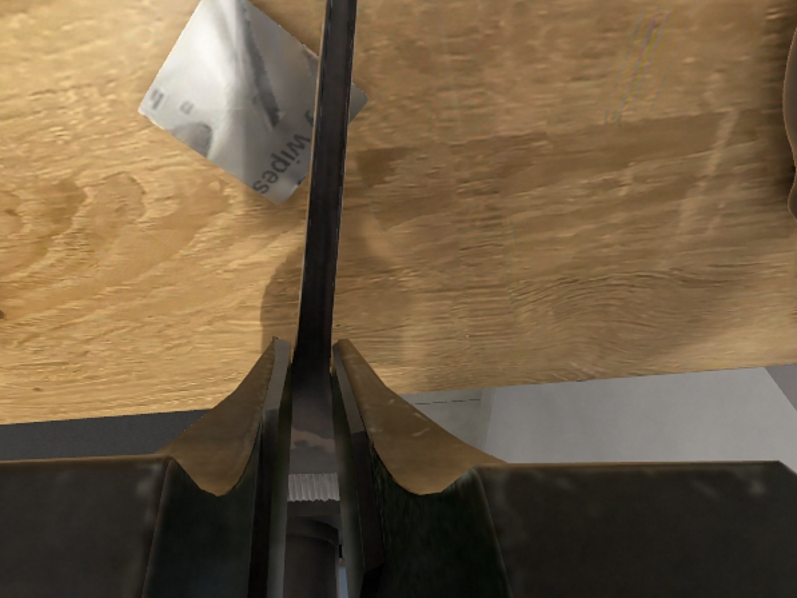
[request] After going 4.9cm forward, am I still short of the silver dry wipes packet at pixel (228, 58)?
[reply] yes
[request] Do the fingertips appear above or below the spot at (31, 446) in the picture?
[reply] above
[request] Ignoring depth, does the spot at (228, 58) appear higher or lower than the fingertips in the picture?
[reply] higher
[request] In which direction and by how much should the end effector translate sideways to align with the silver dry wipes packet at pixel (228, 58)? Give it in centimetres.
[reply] left by 2cm
